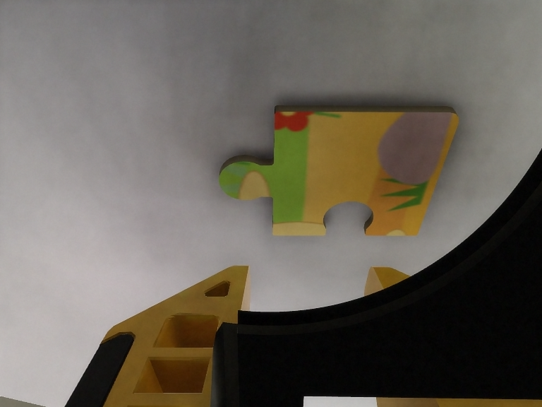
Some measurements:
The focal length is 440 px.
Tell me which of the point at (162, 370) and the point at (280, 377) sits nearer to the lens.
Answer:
the point at (280, 377)
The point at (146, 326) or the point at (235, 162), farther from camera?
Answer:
the point at (235, 162)
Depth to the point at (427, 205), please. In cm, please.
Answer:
12.1 centimetres
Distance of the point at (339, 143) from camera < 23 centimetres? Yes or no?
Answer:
yes
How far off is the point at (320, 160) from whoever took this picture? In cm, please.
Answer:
11.0 centimetres
